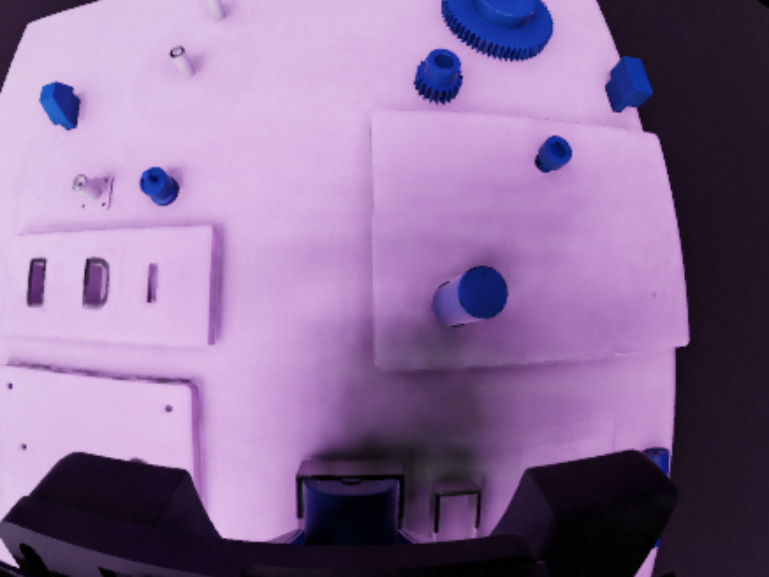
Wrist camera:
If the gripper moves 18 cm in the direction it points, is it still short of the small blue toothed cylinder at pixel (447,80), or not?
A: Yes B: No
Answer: B
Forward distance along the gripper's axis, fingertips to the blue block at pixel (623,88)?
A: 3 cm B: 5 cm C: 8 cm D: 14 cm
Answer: C
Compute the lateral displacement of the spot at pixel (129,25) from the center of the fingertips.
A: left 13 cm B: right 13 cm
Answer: A
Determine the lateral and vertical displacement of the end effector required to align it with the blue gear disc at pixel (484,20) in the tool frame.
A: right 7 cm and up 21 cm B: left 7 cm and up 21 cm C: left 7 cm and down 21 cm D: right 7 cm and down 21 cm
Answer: A
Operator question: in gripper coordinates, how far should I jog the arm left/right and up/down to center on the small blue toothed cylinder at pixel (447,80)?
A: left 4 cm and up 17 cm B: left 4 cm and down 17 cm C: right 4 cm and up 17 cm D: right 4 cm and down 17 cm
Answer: C
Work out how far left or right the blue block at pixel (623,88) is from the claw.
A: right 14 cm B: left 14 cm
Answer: A
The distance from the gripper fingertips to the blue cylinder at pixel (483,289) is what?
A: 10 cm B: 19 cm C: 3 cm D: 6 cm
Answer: A
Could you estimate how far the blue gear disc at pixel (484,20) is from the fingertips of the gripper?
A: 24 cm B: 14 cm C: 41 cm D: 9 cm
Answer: A
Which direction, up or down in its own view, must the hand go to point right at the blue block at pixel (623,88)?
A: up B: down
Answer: A
